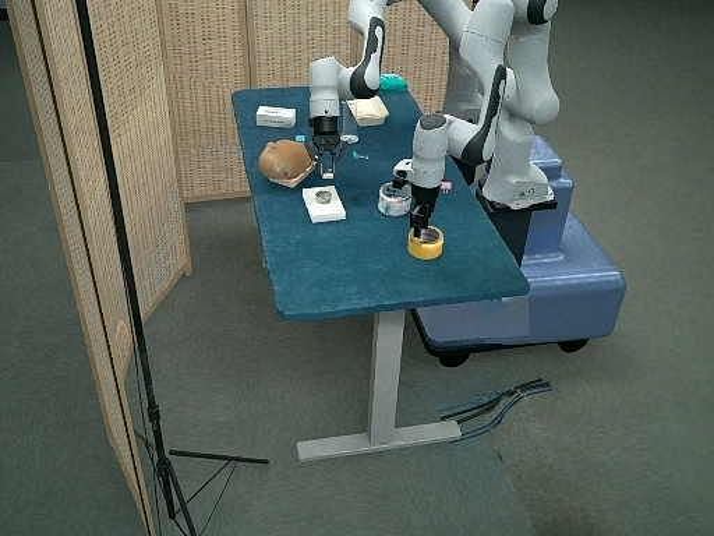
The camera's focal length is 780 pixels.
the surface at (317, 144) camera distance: 7.7 feet
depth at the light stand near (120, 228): 5.4 feet
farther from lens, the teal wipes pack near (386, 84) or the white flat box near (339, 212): the teal wipes pack
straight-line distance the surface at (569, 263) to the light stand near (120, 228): 5.7 feet
